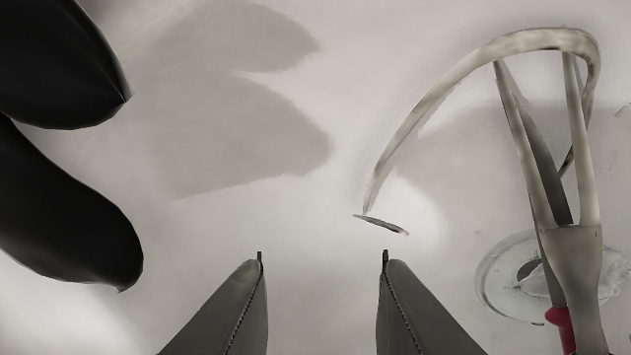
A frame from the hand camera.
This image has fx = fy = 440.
- Work out how far pixel <59, 80> is from the camera's viewpoint. (Unit: millimetres) Answer in a sentence.
- The depth of pixel <59, 80> is 66 mm.
- I'd like the distance from the camera to the black handled carving fork @ <584, 242>. (Unit: millimetres) Answer in a sentence.
- In this image, the depth of the black handled carving fork @ <584, 242> is roughly 147 mm.
- Pick the nearer of pixel <566, 231> and the short dark sealant scrap @ <382, 223>. Answer in a sentence.
- Looking at pixel <566, 231> and the short dark sealant scrap @ <382, 223>, what sits nearer the lens is pixel <566, 231>.
- If you measured from the camera, would pixel <596, 75> or pixel <63, 99> be closer? Answer in a sentence.
- Of pixel <596, 75> and pixel <63, 99>, the shallower in depth is pixel <63, 99>.
- Taking 130 mm as the threshold, is pixel <93, 103> beyond it from the camera? Reply YES or NO.
- NO
- So is pixel <70, 185> further from the camera than 49 mm, would you say? Reply YES or NO.
- YES
